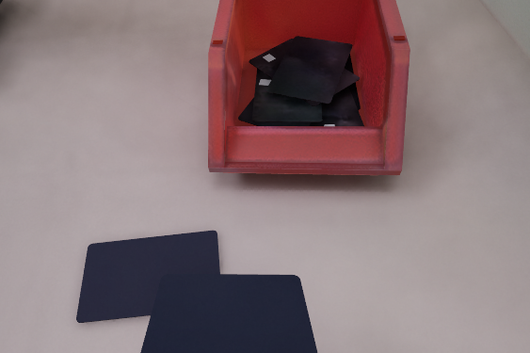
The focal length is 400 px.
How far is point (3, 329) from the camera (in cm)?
23.4
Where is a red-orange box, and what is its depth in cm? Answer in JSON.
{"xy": [322, 8], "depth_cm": 34.5}
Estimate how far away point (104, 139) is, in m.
0.33
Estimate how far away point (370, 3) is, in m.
0.30
